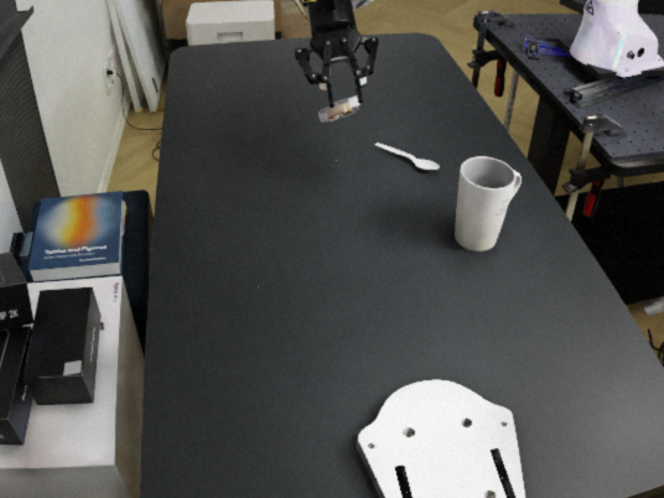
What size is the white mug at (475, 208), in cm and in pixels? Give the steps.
Real size ≈ 14.4 cm
Edge pixels: (460, 245), (497, 160)
Size in the image = √((497 − 460)² + (245 − 160)²) = 93 px
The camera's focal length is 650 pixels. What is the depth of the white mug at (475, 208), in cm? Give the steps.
Distance from the camera = focal length × real size / size in the image = 650 × 14.4 / 93 = 100.6 cm
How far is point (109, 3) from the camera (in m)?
2.55
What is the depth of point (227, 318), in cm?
87.6
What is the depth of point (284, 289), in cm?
92.4
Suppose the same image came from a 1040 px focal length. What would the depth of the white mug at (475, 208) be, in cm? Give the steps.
Distance from the camera = focal length × real size / size in the image = 1040 × 14.4 / 93 = 161.0 cm
